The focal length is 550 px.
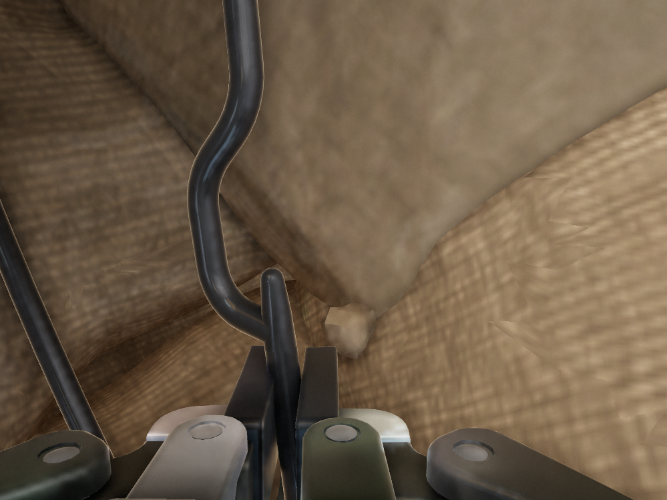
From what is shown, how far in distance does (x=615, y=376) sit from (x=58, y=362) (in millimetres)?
132

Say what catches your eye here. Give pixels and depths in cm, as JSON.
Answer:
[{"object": "black bent wire", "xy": [221, 290], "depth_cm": 11.2}]

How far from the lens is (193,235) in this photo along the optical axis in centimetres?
11.3

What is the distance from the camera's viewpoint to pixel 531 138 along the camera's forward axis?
0.426ft

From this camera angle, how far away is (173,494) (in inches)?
2.63

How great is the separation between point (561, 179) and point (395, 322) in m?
0.061

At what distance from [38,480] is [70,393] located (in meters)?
0.080

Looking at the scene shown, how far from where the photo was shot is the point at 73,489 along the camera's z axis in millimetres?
72

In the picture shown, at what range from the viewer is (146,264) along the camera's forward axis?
0.624ft

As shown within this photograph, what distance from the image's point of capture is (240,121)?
0.341 feet

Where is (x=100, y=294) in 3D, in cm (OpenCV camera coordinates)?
(-8.0, 1.5, 18.8)

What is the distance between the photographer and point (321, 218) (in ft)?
0.520

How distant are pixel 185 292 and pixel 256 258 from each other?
3.0 cm

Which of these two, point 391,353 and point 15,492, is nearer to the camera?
point 15,492

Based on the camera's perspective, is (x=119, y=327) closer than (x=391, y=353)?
No

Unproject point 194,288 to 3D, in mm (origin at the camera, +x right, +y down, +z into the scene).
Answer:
(-53, 14, 208)

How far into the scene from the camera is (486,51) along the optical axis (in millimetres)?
122

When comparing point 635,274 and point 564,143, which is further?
point 564,143
